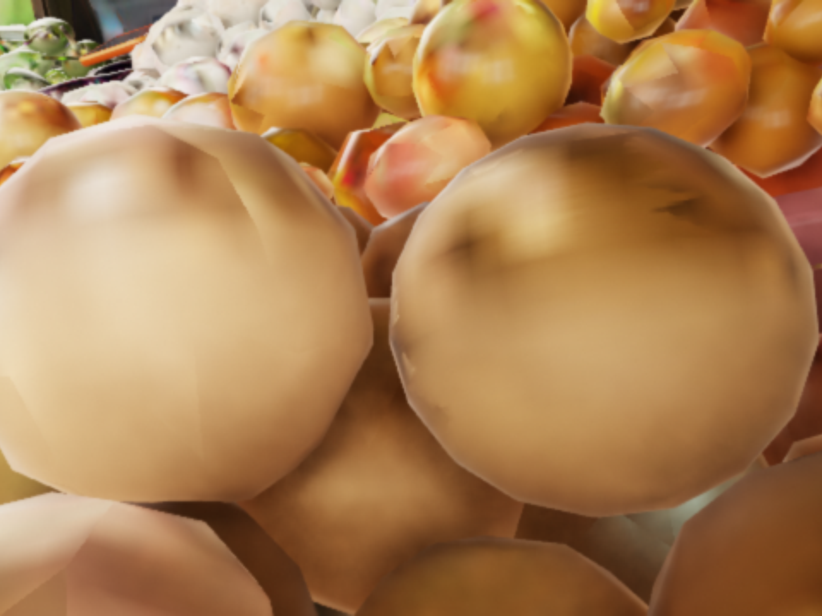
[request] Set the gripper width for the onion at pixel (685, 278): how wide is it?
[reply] Roughly 5.0 cm.
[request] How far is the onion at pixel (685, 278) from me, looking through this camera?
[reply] Roughly 8.9 cm.
